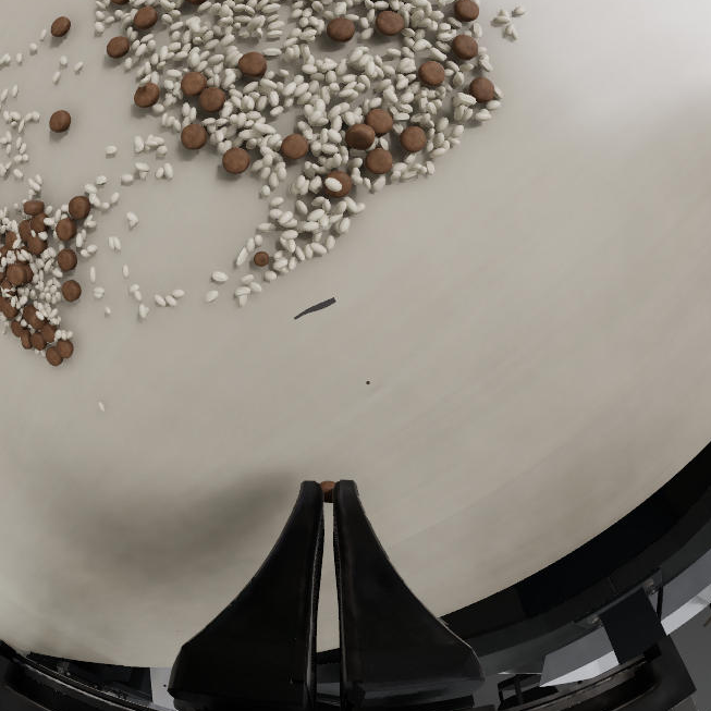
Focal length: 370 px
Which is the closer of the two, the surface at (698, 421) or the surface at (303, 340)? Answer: Should be the surface at (303, 340).
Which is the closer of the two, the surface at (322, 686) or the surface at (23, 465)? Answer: Should be the surface at (23, 465).
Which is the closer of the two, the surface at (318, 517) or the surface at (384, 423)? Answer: Should be the surface at (318, 517).
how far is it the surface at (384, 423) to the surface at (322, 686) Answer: I'd say 28.1 cm.
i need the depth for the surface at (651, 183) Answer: Depth: 9.3 cm.
